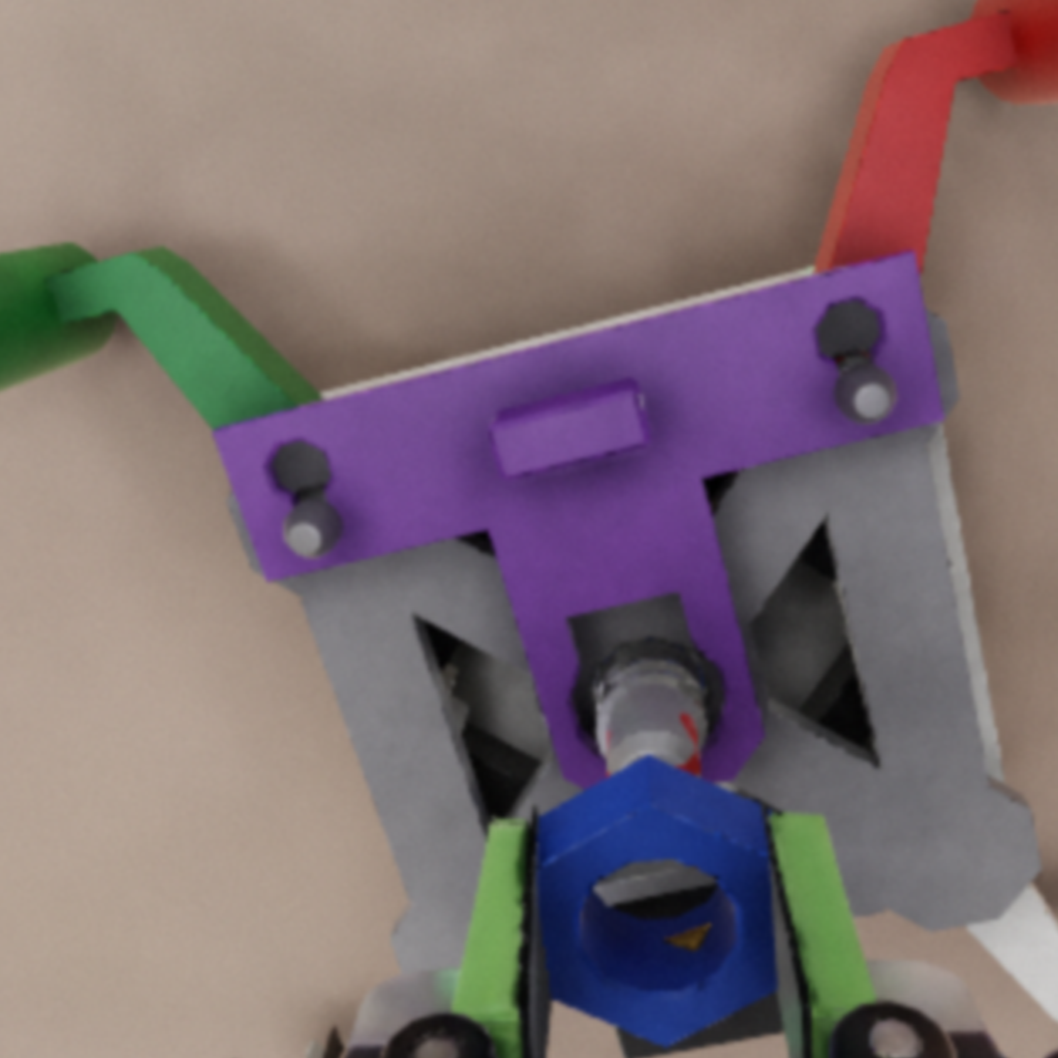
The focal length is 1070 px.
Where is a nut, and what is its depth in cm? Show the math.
Pixel: (722, 955)
Edge pixels: (646, 755), (663, 1047)
Size in the image = √((663 − 646)² + (1047 − 755)²) = 292 px
True size ≈ 4.1 cm
Depth = focal length × true size ÷ size in the image = 1070 × 4.1 ÷ 292 = 15.0 cm
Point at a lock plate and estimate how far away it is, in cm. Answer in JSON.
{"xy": [739, 368], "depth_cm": 18.5}
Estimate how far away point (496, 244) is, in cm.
22.9
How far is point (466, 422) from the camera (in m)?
0.19
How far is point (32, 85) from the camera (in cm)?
22.4
